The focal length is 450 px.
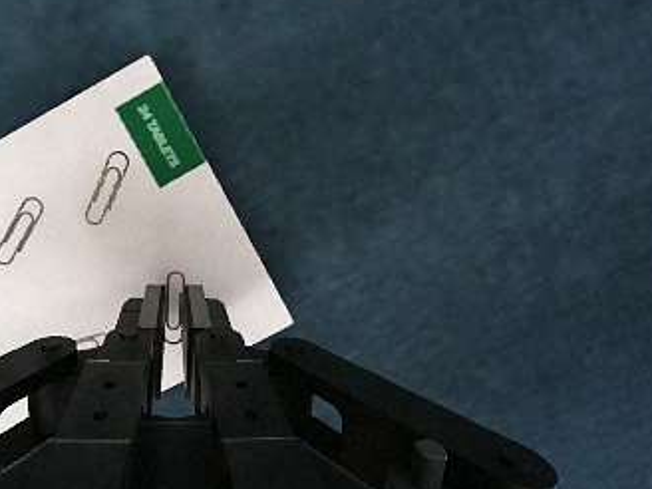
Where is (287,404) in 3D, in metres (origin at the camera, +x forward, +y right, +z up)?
(0.111, -0.011, -0.039)

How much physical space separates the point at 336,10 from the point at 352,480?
16.0 cm

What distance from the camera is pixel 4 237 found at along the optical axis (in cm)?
13.4

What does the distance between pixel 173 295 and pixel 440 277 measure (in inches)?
4.67

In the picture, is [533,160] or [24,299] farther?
[533,160]

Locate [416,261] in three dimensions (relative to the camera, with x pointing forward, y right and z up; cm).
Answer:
(21.4, 3.4, -0.7)

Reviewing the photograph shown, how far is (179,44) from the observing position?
0.521 ft

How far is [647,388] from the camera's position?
271 millimetres

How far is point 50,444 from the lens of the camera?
2.23 inches

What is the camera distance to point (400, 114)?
0.636ft

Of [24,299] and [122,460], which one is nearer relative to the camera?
[122,460]

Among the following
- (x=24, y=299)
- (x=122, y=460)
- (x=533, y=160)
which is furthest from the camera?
(x=533, y=160)

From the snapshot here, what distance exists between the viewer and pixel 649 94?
0.742ft

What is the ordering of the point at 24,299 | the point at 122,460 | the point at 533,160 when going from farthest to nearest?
the point at 533,160 > the point at 24,299 > the point at 122,460

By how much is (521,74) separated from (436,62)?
0.04 meters

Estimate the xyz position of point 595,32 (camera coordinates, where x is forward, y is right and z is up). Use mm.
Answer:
(211, 98, 84)

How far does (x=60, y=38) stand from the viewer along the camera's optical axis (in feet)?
0.47

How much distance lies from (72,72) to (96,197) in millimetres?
51

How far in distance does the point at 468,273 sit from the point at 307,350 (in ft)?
0.42

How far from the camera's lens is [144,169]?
145mm

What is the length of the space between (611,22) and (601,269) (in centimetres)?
10.3

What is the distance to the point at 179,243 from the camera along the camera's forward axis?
0.511 ft
